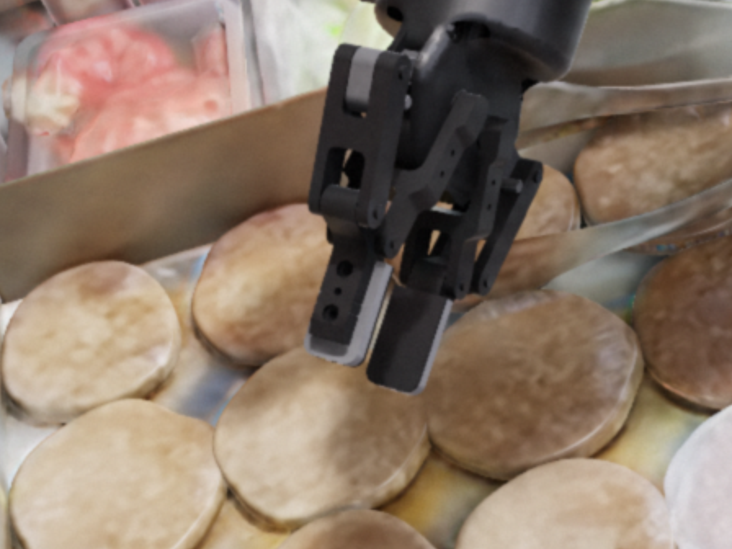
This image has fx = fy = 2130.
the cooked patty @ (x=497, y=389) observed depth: 96.3 centimetres.
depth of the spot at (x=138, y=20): 136.7 centimetres.
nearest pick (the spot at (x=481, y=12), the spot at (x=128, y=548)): The spot at (x=481, y=12).
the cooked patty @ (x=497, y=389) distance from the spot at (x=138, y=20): 50.2 centimetres.
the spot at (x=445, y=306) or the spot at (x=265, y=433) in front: The spot at (x=445, y=306).
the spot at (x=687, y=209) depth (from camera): 99.1 centimetres.
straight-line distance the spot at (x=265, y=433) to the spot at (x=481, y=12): 30.5 centimetres.
